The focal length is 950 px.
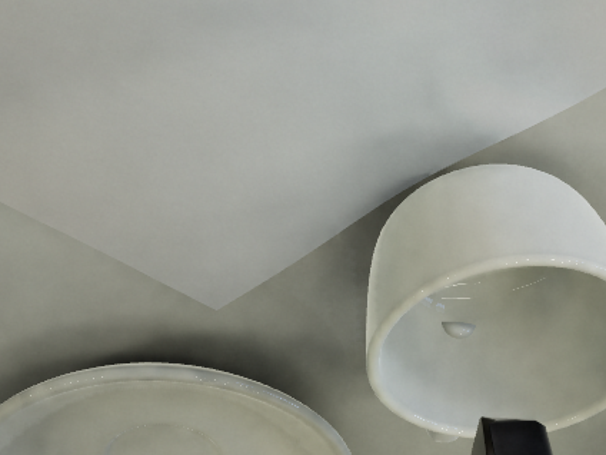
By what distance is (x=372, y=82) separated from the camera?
0.707 ft

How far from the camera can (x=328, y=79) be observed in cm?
21.5

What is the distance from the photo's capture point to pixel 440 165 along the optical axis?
23.3 cm

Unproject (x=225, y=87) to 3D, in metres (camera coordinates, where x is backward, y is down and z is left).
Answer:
(-0.216, -0.032, 0.018)

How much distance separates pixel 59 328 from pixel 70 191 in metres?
0.054

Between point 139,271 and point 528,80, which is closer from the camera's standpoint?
point 528,80

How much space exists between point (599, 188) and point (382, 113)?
0.062m

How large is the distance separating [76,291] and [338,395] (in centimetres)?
8.9

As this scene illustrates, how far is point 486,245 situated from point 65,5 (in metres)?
0.101

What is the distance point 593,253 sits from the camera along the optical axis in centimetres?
19.2

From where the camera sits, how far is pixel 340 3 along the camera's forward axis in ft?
0.662

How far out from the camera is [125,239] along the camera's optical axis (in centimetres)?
24.8

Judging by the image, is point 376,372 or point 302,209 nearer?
point 376,372

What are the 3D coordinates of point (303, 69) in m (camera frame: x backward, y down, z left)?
(-0.213, -0.035, 0.000)

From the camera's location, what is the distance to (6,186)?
23.5cm

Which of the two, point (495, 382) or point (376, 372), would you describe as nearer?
point (376, 372)

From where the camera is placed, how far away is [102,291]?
10.34 inches
